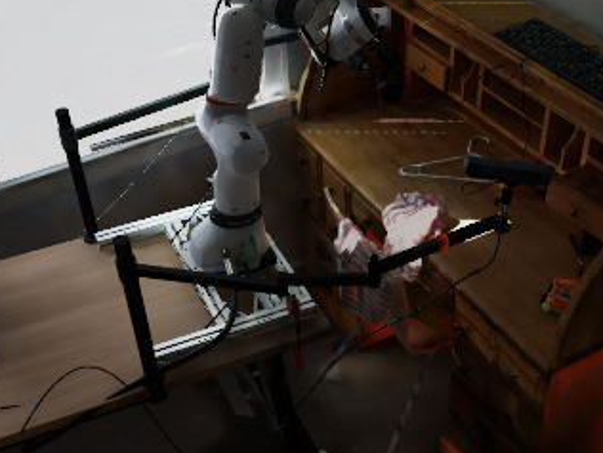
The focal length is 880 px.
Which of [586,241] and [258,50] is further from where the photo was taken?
[586,241]

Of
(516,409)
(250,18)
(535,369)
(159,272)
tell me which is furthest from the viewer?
(516,409)

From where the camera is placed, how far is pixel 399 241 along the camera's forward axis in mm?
2341

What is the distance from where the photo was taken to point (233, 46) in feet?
6.154

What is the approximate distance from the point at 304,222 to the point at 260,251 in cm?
86.4

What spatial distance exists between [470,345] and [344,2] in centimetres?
93.1

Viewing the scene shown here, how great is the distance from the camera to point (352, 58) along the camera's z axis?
2369 mm

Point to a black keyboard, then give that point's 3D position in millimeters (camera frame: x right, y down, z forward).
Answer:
(573, 65), at (649, -382, 2118)

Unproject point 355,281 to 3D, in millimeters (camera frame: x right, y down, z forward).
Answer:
(103, 105, 1668)

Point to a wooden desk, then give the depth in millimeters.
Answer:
[479, 54], 2344 millimeters

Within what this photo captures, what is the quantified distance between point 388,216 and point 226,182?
56.1cm

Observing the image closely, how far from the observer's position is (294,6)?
1853 millimetres

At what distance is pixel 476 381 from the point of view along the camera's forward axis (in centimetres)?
230.5

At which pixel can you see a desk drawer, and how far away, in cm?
(493, 442), 232.5 cm

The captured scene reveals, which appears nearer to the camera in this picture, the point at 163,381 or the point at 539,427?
the point at 163,381

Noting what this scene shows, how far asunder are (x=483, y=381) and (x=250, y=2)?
1.114 metres

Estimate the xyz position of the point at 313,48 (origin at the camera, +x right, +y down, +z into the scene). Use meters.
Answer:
(0.031, -0.441, 2.201)

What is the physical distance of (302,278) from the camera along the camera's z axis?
1672 mm

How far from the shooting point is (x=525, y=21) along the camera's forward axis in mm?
2314

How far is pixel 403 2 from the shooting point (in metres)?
2.616
